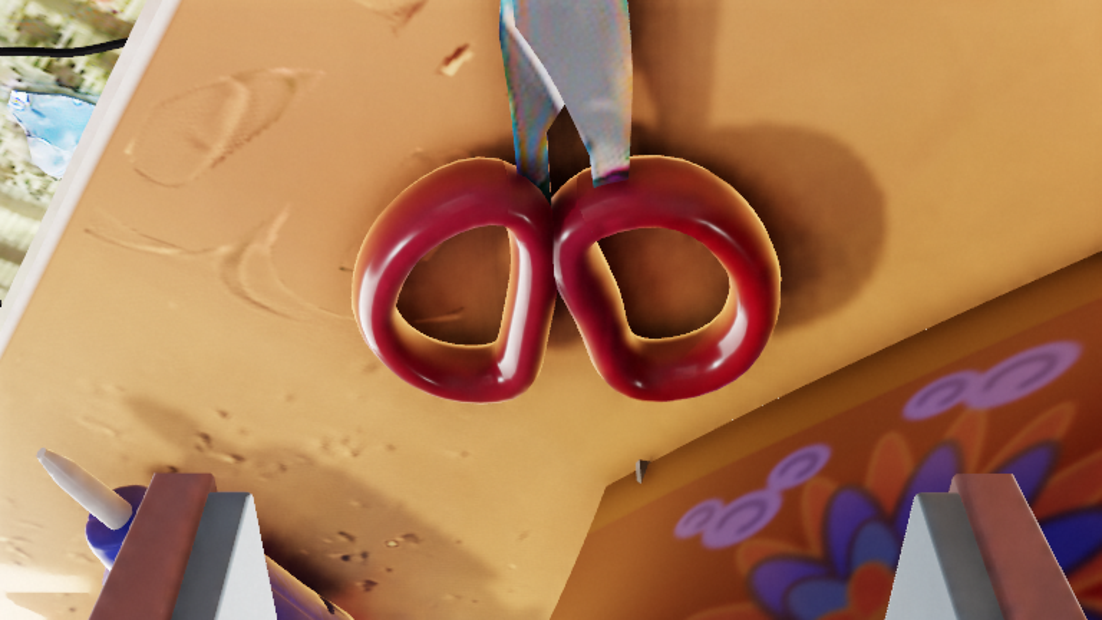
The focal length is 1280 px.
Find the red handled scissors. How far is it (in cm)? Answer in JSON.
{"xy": [556, 65], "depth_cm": 17.2}
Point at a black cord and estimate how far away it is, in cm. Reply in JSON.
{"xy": [10, 52], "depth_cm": 53.4}
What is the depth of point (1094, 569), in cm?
16.5
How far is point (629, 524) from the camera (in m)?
0.261
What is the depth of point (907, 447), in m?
0.212
